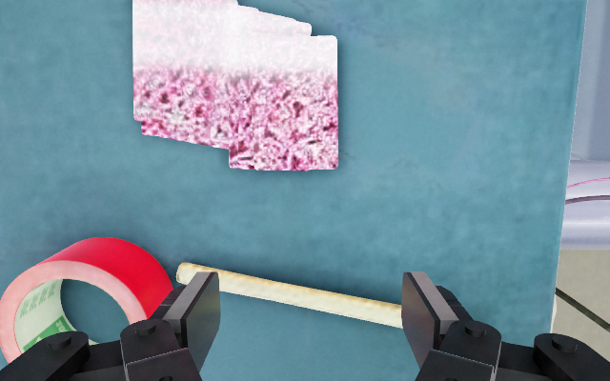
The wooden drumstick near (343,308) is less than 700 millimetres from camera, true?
yes
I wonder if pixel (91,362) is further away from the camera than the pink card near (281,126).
no
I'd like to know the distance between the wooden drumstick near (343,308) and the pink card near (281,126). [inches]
~5 inches
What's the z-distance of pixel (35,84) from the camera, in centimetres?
~28 centimetres
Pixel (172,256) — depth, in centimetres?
~30 centimetres
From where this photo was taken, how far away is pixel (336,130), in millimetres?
~273 millimetres
